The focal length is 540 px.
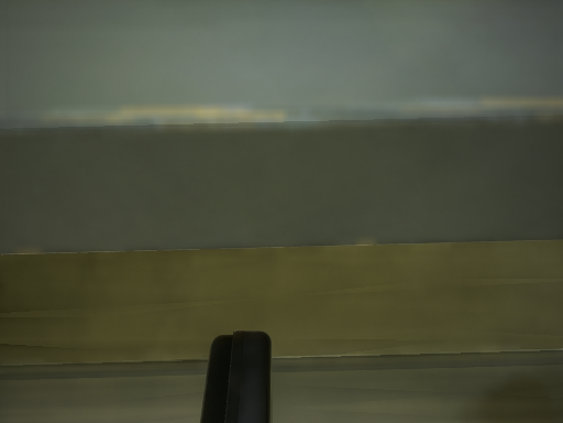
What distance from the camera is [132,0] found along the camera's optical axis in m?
0.077

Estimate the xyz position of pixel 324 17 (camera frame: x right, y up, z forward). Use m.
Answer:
(0.006, 0.026, 0.073)

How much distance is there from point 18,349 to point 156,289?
5.4cm

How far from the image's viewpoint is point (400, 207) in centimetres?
6.5

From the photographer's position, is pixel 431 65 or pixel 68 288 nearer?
pixel 431 65

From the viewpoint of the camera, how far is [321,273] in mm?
213

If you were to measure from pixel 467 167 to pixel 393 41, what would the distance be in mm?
19

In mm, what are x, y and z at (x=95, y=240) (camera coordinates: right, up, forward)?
(-23, -4, 68)

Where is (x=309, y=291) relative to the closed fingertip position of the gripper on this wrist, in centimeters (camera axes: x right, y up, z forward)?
(1.8, -0.3, 11.1)

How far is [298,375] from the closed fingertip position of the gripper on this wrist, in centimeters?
9.2

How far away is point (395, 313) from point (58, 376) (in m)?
0.123

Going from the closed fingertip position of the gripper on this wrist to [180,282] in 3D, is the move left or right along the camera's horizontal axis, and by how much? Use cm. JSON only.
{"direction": "left", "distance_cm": 3.3}

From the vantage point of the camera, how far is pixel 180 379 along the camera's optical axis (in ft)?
0.603

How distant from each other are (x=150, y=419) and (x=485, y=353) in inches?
4.61

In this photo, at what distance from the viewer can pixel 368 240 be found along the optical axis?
0.226 feet

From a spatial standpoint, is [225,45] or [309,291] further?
[309,291]

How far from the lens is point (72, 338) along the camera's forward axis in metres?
0.200

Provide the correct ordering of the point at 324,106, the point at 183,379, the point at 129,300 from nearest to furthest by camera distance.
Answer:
the point at 324,106
the point at 183,379
the point at 129,300

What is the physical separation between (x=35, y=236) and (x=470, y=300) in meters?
0.177

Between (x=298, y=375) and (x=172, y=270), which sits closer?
(x=298, y=375)

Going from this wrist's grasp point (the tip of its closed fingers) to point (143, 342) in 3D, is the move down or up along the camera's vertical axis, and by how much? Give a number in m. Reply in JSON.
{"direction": "down", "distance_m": 0.020}

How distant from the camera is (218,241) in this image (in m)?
0.068

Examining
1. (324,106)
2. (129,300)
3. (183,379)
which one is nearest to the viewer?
(324,106)

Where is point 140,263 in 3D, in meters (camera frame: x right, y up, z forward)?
(-0.057, -0.021, 0.216)

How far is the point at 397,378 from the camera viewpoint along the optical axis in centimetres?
18.3

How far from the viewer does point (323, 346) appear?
0.648 feet

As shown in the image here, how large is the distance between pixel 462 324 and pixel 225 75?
16.9cm
